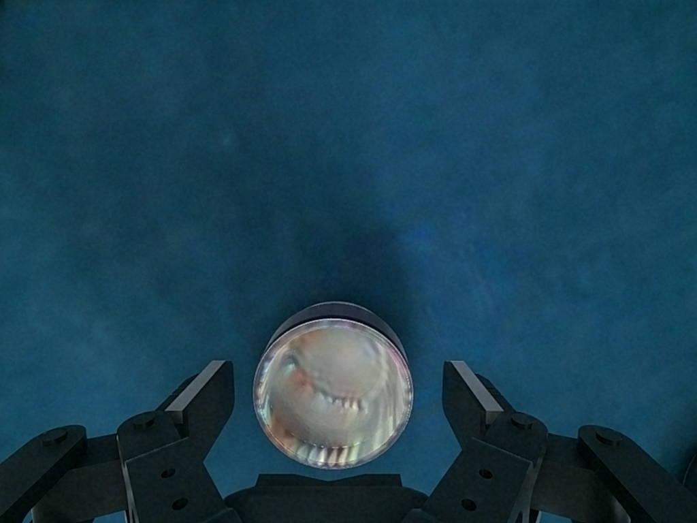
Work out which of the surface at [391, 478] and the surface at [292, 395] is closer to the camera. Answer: surface at [391, 478]
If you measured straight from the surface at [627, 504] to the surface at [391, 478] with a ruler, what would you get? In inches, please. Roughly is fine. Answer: 2
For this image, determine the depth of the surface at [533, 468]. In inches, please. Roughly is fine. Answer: 3
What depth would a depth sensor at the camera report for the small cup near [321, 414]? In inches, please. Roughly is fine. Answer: 6
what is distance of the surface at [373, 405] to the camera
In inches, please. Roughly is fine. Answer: 6
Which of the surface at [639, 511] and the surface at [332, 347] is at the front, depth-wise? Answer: surface at [639, 511]
